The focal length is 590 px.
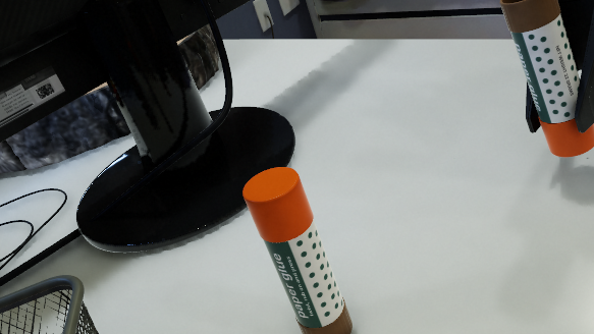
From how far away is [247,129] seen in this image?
0.558 metres

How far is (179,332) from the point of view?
1.213ft

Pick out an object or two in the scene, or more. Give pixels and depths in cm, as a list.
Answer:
- black cables [220,50]: 49.6 cm
- mesh pen holder [35,294]: 25.8 cm

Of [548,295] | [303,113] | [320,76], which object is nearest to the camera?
[548,295]

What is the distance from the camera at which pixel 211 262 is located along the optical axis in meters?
0.420

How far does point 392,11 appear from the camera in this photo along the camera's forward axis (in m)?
2.087

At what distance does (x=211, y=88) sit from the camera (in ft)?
2.315

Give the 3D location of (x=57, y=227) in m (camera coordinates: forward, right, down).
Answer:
(0.532, -0.215, 0.054)

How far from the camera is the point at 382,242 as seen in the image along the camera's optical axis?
382mm

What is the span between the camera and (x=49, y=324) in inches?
16.42

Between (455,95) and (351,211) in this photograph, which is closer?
(351,211)

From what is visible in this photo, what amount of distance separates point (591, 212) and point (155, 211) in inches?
12.49

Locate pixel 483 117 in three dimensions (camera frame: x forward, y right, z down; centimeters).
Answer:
(47.1, 14.9, -4.0)

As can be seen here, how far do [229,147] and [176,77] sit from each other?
0.088 metres

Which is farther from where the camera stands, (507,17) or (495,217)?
(495,217)

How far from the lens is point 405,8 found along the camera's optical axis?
204.9cm

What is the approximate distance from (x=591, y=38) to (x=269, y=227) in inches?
8.65

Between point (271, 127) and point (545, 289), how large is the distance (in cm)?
30.2
